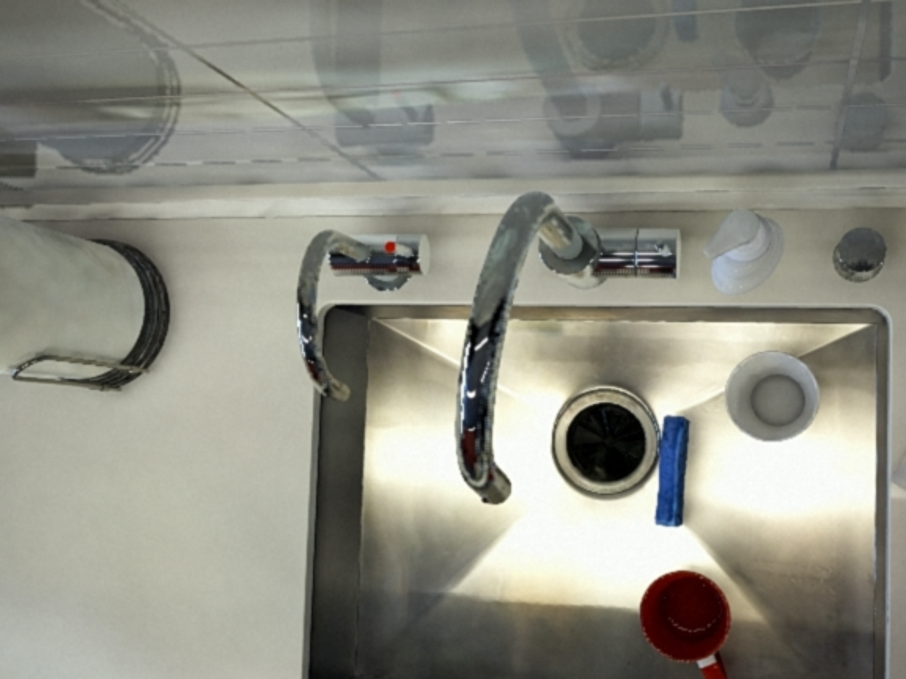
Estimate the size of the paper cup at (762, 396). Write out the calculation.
Physical size ≈ 8.9 cm
Opposite edges: (725, 396), (819, 396)
Size in pixels = 819 - 725 = 94 px
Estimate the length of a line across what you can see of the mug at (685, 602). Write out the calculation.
Physical size ≈ 8.8 cm
Opposite edges: (682, 661), (687, 570)
Size in pixels = sqrt((687 - 682)^2 + (661 - 570)^2) = 91 px
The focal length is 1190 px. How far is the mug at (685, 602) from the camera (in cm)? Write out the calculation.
Distance = focal length * physical size / size in pixels = 1190 * 8.8 / 91 = 115.1 cm
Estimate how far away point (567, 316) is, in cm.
130.1
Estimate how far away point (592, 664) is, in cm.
130.4
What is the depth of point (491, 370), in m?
0.808
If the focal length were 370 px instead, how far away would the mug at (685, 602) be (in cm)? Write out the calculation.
Distance = focal length * physical size / size in pixels = 370 * 8.8 / 91 = 35.8 cm
